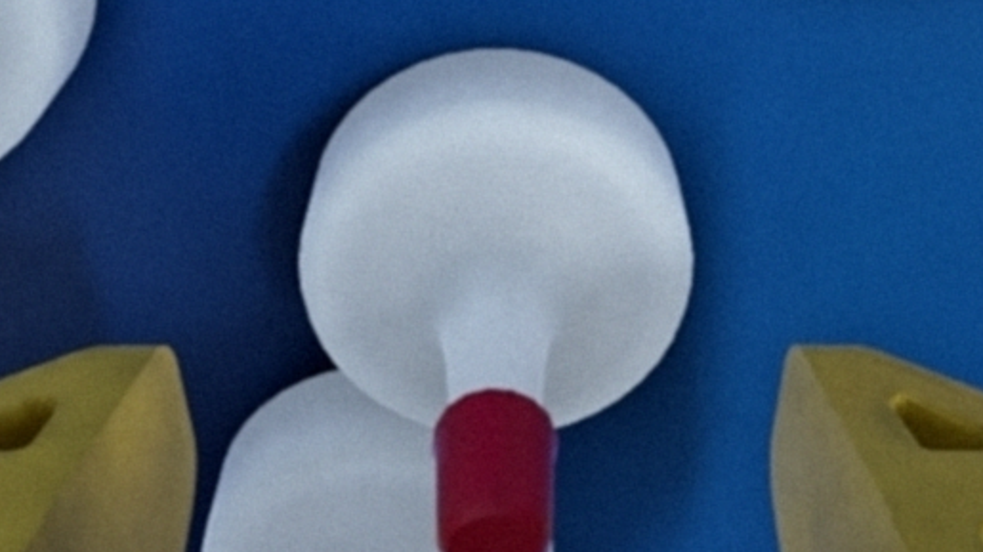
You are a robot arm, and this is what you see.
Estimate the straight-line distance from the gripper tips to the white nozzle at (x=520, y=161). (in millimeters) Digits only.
19

